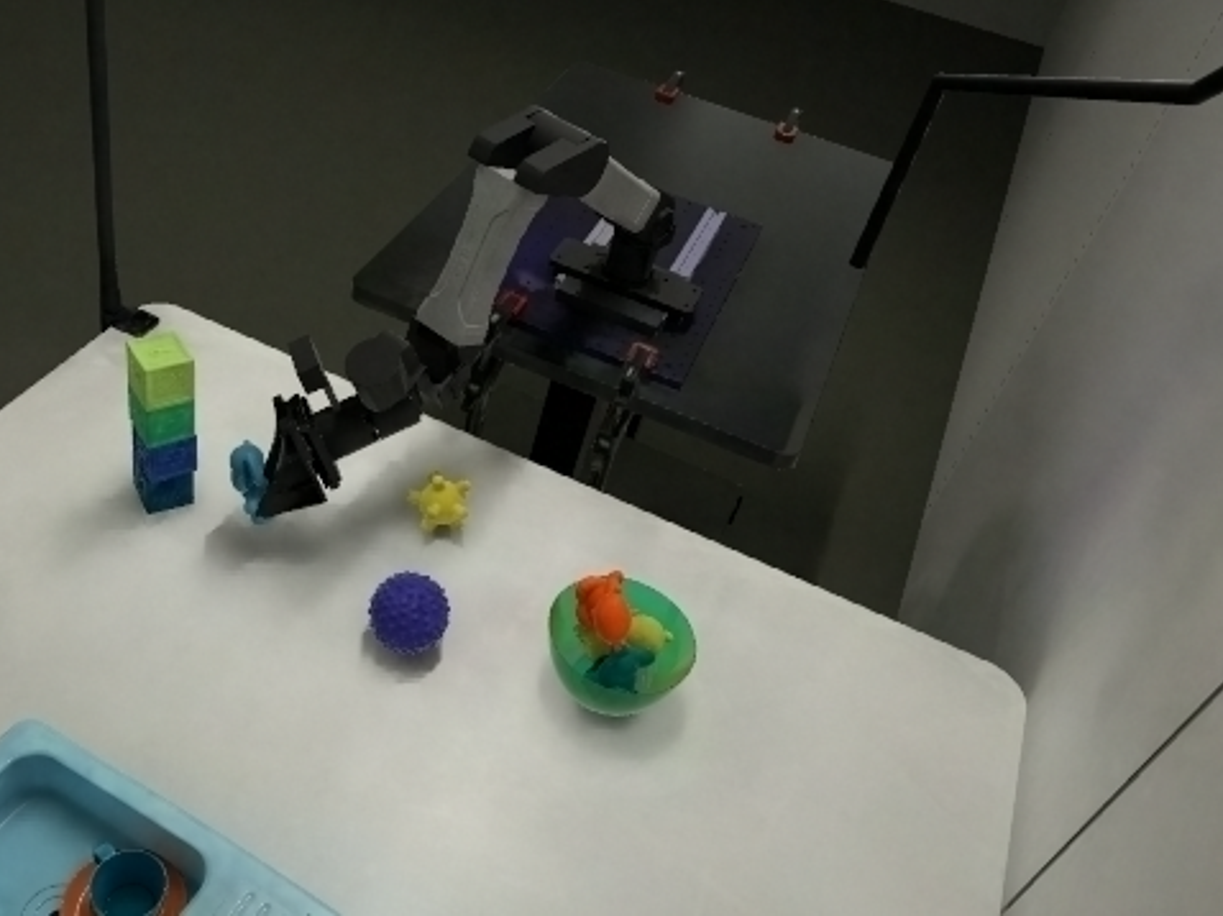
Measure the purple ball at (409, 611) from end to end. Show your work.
True size ~ 8.0 cm
Edge pixels: (409, 573), (409, 652)
Size in pixels = 652 - 573 = 79 px
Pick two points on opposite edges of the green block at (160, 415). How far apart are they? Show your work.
True size ~ 6.7 cm
Edge pixels: (131, 415), (193, 415)
Size in pixels = 193 - 131 = 62 px
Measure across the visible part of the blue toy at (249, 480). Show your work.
True size ~ 9.0 cm
Edge pixels: (243, 445), (257, 524)
Size in pixels = sqrt((257 - 243)**2 + (524 - 445)**2) = 80 px
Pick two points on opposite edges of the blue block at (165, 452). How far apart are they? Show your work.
True size ~ 7.2 cm
Edge pixels: (133, 452), (197, 452)
Size in pixels = 197 - 133 = 64 px
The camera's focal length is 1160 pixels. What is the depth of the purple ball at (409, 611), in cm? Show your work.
Depth = focal length * true size / size in pixels = 1160 * 8.0 / 79 = 117.5 cm
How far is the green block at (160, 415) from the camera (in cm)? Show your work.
Depth = focal length * true size / size in pixels = 1160 * 6.7 / 62 = 125.4 cm
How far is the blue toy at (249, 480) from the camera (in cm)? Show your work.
Depth = focal length * true size / size in pixels = 1160 * 9.0 / 80 = 130.5 cm
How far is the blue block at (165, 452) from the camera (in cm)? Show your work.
Depth = focal length * true size / size in pixels = 1160 * 7.2 / 64 = 130.5 cm
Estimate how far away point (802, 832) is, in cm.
112.8
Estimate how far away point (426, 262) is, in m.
1.568
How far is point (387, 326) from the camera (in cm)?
288.2
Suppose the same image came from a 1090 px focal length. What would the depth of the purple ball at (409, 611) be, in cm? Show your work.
Depth = focal length * true size / size in pixels = 1090 * 8.0 / 79 = 110.4 cm
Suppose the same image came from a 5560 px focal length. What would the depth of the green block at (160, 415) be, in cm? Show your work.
Depth = focal length * true size / size in pixels = 5560 * 6.7 / 62 = 600.8 cm
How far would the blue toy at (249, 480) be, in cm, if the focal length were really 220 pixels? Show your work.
Depth = focal length * true size / size in pixels = 220 * 9.0 / 80 = 24.8 cm
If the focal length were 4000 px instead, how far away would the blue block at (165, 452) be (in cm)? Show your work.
Depth = focal length * true size / size in pixels = 4000 * 7.2 / 64 = 450.0 cm
